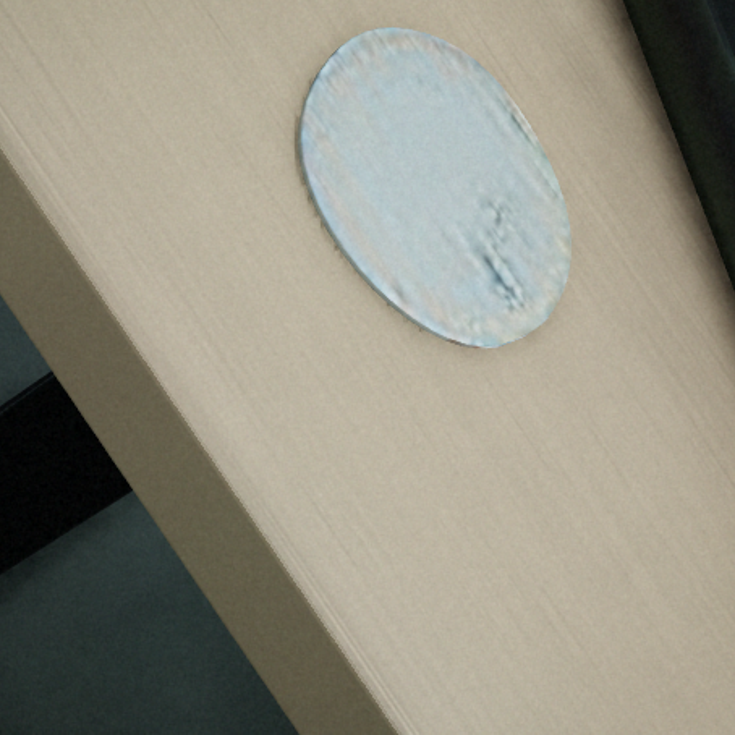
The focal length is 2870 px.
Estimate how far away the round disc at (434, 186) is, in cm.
62.3
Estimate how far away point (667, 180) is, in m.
0.682
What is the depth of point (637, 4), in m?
0.691
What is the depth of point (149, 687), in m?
1.448
